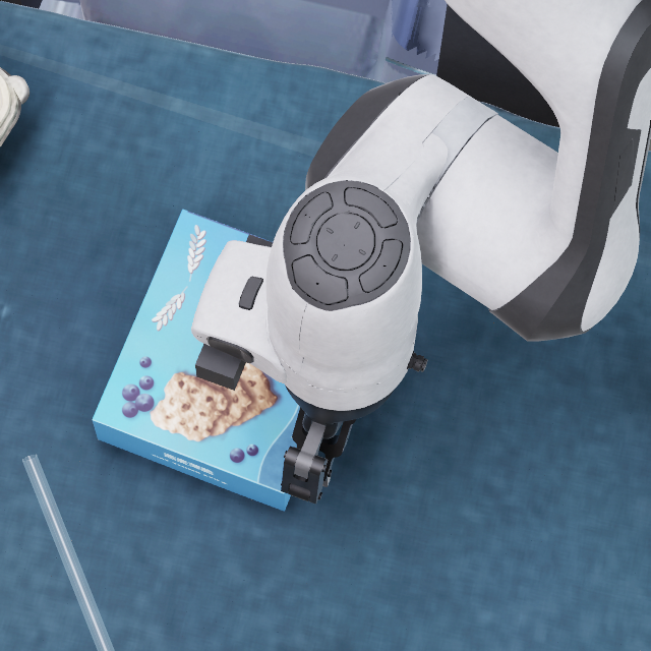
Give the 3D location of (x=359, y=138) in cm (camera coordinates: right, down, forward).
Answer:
(1.9, -10.5, 132.5)

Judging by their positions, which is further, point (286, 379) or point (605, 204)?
point (286, 379)

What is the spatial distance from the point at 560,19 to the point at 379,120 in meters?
0.198

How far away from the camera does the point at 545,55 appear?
1168 mm

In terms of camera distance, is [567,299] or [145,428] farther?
[145,428]

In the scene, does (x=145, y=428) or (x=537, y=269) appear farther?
(x=145, y=428)

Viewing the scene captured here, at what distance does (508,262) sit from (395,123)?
100mm

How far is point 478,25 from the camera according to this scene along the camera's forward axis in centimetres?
117.2

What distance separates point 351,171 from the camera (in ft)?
4.220

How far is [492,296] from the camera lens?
52.23 inches

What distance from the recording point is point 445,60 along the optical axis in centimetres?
183.2

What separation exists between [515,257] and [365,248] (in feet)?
0.305

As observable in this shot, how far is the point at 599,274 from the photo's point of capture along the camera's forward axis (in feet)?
4.268

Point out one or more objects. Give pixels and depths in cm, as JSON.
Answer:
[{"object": "clear straw", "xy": [72, 561], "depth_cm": 156.5}]

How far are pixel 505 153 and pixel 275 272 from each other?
0.148 meters

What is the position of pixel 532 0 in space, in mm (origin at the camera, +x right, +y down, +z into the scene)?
(100, -156, 1138)

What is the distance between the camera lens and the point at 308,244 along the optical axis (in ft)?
4.155

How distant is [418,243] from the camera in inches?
50.52
